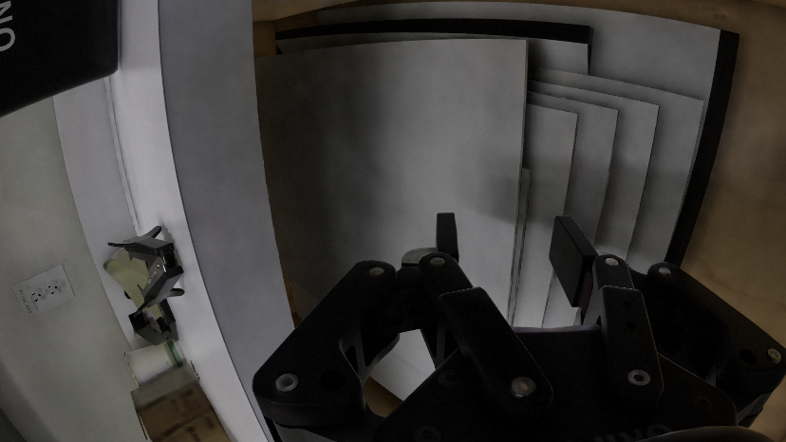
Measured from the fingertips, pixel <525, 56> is 8 cm away.
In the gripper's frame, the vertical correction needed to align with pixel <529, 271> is 3 cm down.
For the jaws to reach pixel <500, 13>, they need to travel 0 cm right, 9 cm up and 6 cm forward.
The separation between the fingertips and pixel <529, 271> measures 4 cm.
